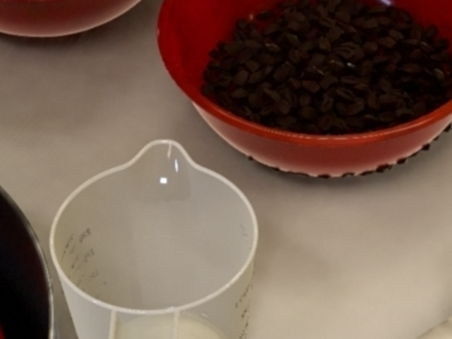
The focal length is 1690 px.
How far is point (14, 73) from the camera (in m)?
0.859
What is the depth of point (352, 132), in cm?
79.9
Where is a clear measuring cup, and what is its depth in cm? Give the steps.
Position in the image: (125, 288)
Endpoints: (74, 326), (252, 268)
Span in the image = √((252 − 74)² + (326 − 268)²) = 187 px
Physical span ≈ 7.6 cm
Depth = focal length × physical span ÷ span in the image = 1690 × 7.6 ÷ 187 = 68.7 cm
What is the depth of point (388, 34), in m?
0.859
